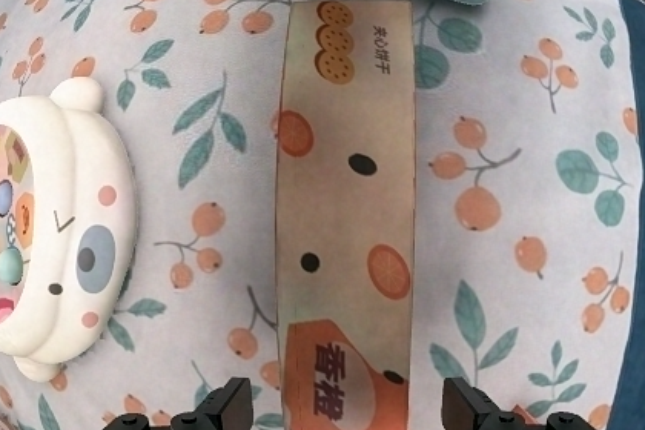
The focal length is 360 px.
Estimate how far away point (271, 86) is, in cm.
19.8
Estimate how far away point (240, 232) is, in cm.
20.1
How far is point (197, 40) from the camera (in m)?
0.190
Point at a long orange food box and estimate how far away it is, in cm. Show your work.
Pixel: (326, 106)
Opposite edges: (274, 236), (414, 236)
Apparent size = 414 - 274 = 140 px
True size ≈ 4.9 cm
Distance = focal length * true size / apparent size = 360 * 4.9 / 140 = 12.6 cm
